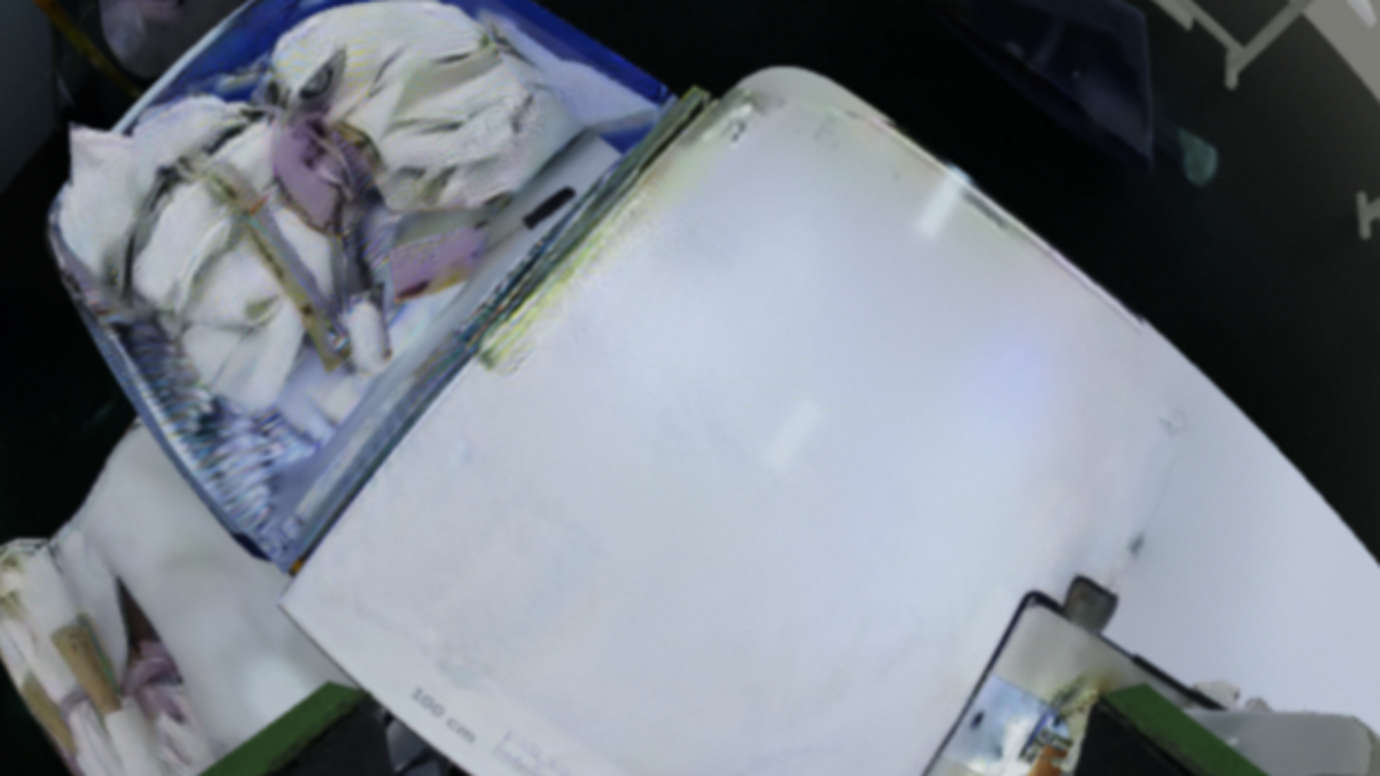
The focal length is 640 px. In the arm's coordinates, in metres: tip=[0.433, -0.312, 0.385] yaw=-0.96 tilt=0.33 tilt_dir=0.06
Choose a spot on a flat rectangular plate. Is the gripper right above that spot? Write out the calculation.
Flat rectangular plate: at (971, 744)
Going straight down, the gripper lands at: (643, 595)
Offset right in the picture ≈ 0.213 m
Offset up in the picture ≈ -0.116 m
Picture right, in the arm's axes = (cos(yaw), sin(yaw)) = (cos(-0.96), sin(-0.96)) = (0.574, -0.819)
Picture up, in the arm's axes = (-sin(yaw), cos(yaw)) = (0.819, 0.574)
Move = offset right * picture right + offset up * picture up = 0.213 * (0.574, -0.819) + (-0.116) * (0.819, 0.574) = (0.027, -0.241) m
Goal = tip + move = (0.433, -0.312) + (0.027, -0.241) = (0.460, -0.553) m
Length of the move = sqrt(0.027^2 + (-0.241)^2) = 0.243 m
Lined up (within 0.02 m)? 0.243 >= 0.02, so no
